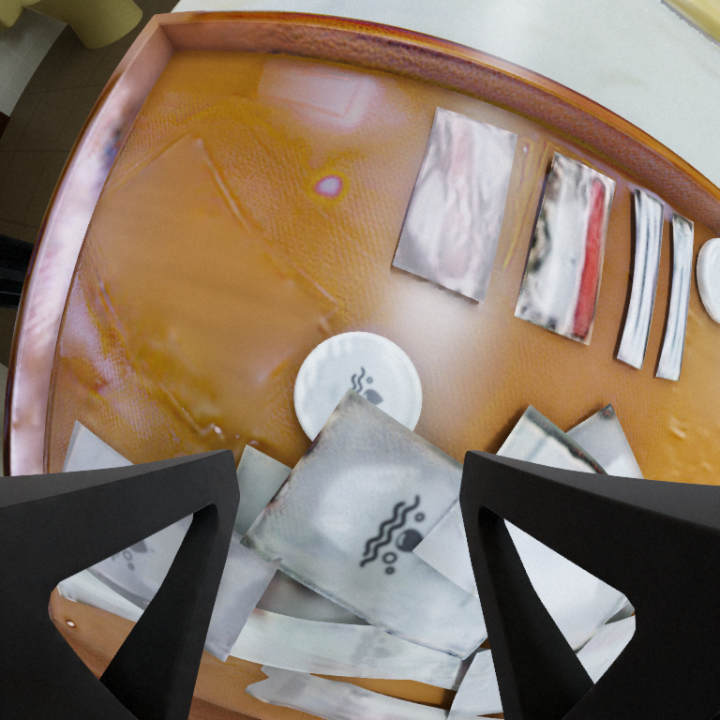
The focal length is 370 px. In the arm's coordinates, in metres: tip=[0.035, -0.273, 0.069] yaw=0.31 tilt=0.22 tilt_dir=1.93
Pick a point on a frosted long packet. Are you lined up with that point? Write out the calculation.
Frosted long packet: pixel (254, 642)
Spot straight below the gripper: (353, 439)
Offset right in the image ≈ -0.043 m
Offset up in the image ≈ -0.095 m
Image right, in the arm's axes = (cos(yaw), sin(yaw)) = (cos(0.31), sin(0.31)) = (0.952, 0.305)
Image up, in the arm's axes = (-sin(yaw), cos(yaw)) = (-0.305, 0.952)
Move = offset right × image right + offset up × image up = -0.043 × (0.952, 0.305) + (-0.095) × (-0.305, 0.952) = (-0.012, -0.104) m
Target = tip + move = (0.035, -0.273) + (-0.012, -0.104) = (0.023, -0.377) m
Length of the move = √((-0.012)² + (-0.104)²) = 0.105 m
Lined up (within 0.02 m)? 0.105 ≥ 0.02, so no
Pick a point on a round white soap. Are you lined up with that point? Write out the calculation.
Round white soap: pixel (318, 393)
Spot straight below the gripper: (353, 439)
Offset right in the image ≈ -0.011 m
Offset up in the image ≈ 0.015 m
Image right, in the arm's axes = (cos(yaw), sin(yaw)) = (cos(0.31), sin(0.31)) = (0.952, 0.305)
Image up, in the arm's axes = (-sin(yaw), cos(yaw)) = (-0.305, 0.952)
Move = offset right × image right + offset up × image up = -0.011 × (0.952, 0.305) + 0.015 × (-0.305, 0.952) = (-0.015, 0.011) m
Target = tip + move = (0.035, -0.273) + (-0.015, 0.011) = (0.020, -0.262) m
Length of the move = √((-0.015)² + 0.011²) = 0.019 m
Lined up (within 0.02 m)? 0.019 < 0.02, so yes
